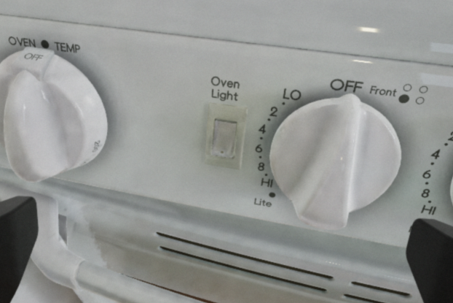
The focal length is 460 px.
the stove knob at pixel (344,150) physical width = 51 millimeters.
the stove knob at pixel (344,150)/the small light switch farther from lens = The small light switch.
